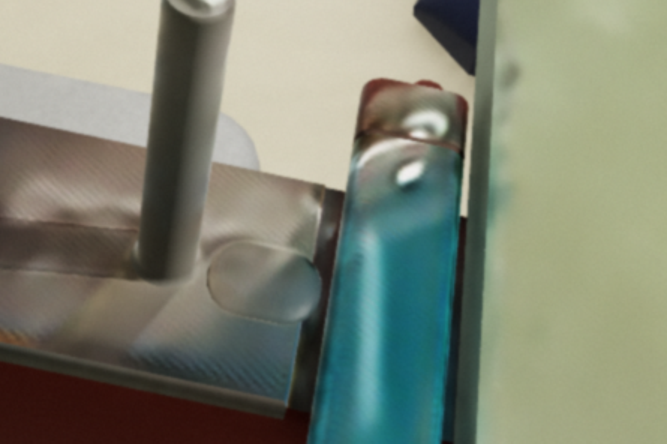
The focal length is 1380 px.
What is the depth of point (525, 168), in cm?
25.7
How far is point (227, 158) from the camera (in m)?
1.03
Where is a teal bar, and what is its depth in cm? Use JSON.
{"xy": [387, 404], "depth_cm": 22.8}
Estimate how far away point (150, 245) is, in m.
0.24
